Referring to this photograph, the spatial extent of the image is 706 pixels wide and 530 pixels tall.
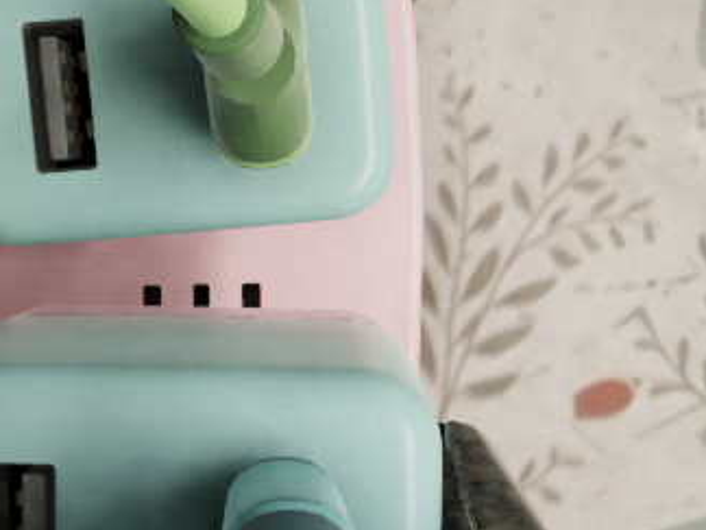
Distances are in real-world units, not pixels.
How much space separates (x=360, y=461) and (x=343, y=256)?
0.08 m

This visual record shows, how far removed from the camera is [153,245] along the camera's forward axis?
157 millimetres

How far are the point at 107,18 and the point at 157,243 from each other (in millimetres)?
52

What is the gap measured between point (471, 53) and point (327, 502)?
0.422 ft

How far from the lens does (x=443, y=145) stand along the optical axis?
19.0cm

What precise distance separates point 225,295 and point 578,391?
65 millimetres

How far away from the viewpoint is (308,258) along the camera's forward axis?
15.8 centimetres

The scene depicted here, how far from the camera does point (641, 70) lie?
191 millimetres

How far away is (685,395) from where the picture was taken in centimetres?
19.5

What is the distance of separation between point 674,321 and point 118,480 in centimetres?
12.9

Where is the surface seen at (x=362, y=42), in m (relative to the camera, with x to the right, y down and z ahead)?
(0.001, -0.019, 0.110)

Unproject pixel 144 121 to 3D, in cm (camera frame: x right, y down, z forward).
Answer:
(-1.8, -1.3, 11.0)

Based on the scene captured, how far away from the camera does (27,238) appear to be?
0.11 meters

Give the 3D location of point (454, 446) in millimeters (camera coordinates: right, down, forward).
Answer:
(8, 15, 102)

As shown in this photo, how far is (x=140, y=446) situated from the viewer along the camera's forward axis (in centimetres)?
8.3

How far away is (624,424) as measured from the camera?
195 mm

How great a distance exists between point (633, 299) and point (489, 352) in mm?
23

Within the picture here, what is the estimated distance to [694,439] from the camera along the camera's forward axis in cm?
19.6
